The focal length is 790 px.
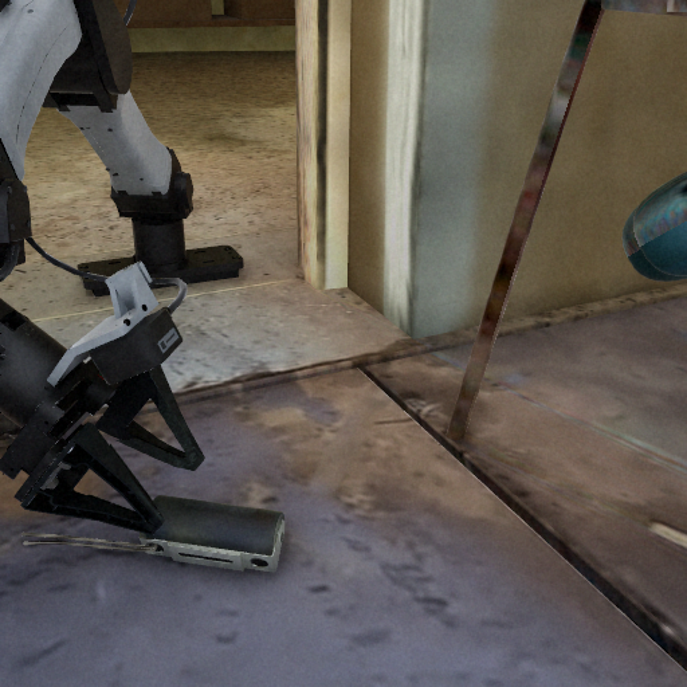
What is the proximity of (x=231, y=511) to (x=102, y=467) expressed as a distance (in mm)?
108

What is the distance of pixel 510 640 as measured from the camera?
49.5cm

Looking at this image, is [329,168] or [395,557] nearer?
[395,557]

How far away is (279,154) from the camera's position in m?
1.647

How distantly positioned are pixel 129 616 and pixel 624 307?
2.290ft

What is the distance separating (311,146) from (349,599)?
567 mm

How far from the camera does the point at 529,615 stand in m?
0.515

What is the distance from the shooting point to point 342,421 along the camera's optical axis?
0.724 m

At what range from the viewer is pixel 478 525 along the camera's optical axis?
59.5cm

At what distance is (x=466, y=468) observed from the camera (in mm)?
661

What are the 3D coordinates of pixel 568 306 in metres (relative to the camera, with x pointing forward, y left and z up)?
(0.954, -0.271, 0.044)

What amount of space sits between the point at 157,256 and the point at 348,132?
0.275 m

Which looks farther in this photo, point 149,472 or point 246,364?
point 246,364

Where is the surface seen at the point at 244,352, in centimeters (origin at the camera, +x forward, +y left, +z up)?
(83.1, 10.3, -0.9)

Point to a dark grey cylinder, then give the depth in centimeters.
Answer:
(243,529), 54.0 centimeters

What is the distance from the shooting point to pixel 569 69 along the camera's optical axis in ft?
1.884

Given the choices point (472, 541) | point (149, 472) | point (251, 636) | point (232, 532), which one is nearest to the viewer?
point (251, 636)

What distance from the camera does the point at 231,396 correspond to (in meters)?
0.762
